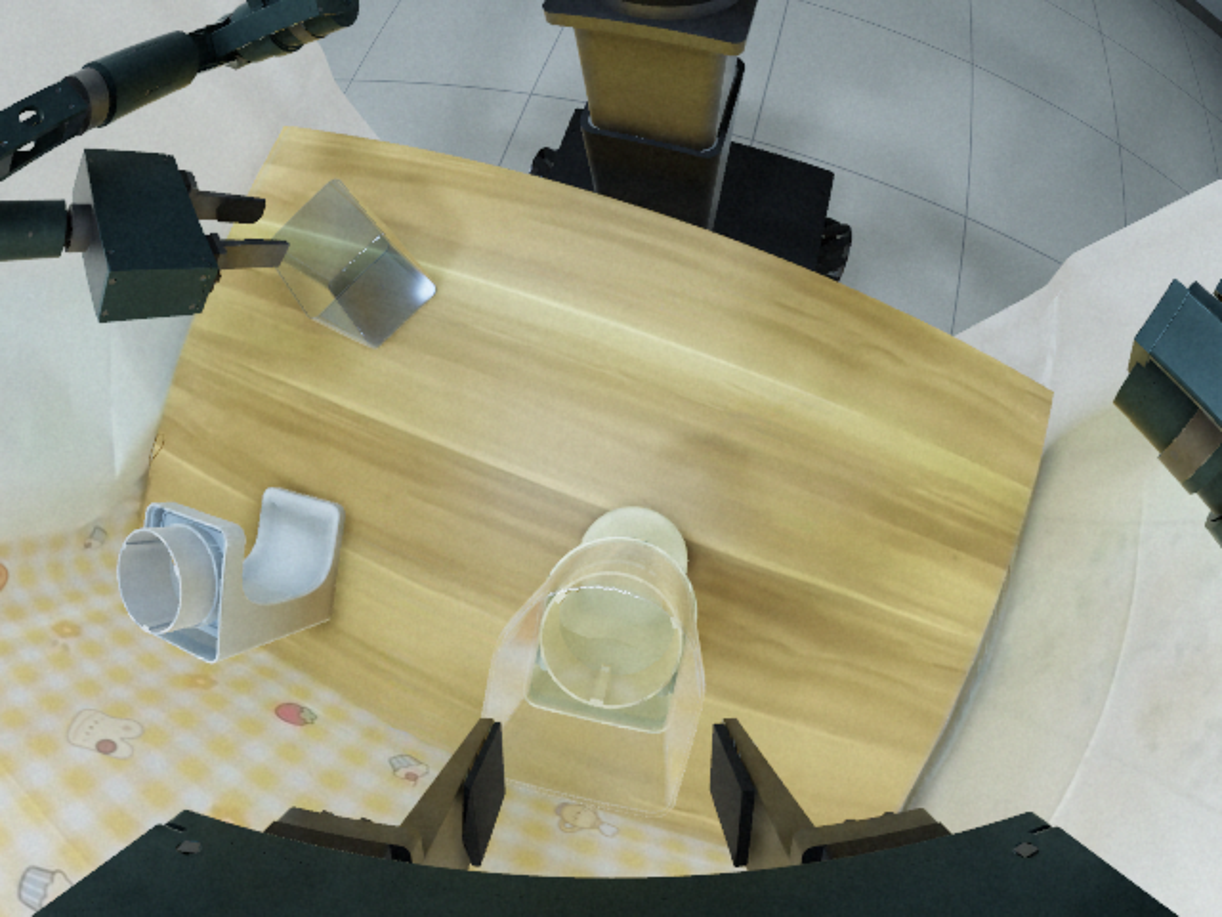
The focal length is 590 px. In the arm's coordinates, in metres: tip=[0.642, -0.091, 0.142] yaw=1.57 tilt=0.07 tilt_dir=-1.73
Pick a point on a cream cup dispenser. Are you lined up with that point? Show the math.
Cream cup dispenser: pixel (653, 524)
Going straight down, the gripper lands at: (623, 672)
Offset right in the image ≈ 0.013 m
Offset up in the image ≈ 0.045 m
Image right, in the arm's axes = (cos(yaw), sin(yaw)) = (cos(1.57), sin(1.57)) = (0.001, 1.000)
Image up, in the arm's axes = (-sin(yaw), cos(yaw)) = (-1.000, 0.001)
Move = offset right · image right + offset up · image up = 0.013 · (0.001, 1.000) + 0.045 · (-1.000, 0.001) = (-0.045, 0.013) m
New position = tip + move = (0.642, -0.091) + (-0.045, 0.013) = (0.597, -0.078) m
Distance to move = √((-0.045)² + 0.013²) = 0.047 m
Lined up (within 0.02 m)? 0.047 ≥ 0.02, so no
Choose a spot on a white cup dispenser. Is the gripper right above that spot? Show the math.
White cup dispenser: pixel (241, 614)
Going straight down, the gripper lands at: (623, 672)
Offset right in the image ≈ -0.320 m
Offset up in the image ≈ -0.029 m (as if seen from straight overhead; perspective puts the point's pixel above the landing spot)
Image right, in the arm's axes = (cos(yaw), sin(yaw)) = (cos(1.57), sin(1.57)) = (0.001, 1.000)
Image up, in the arm's axes = (-sin(yaw), cos(yaw)) = (-1.000, 0.001)
Move = offset right · image right + offset up · image up = -0.320 · (0.001, 1.000) + (-0.029) · (-1.000, 0.001) = (0.029, -0.320) m
New position = tip + move = (0.642, -0.091) + (0.029, -0.320) = (0.671, -0.411) m
Distance to move = √(0.029² + (-0.320)²) = 0.321 m
Lined up (within 0.02 m)? 0.321 ≥ 0.02, so no
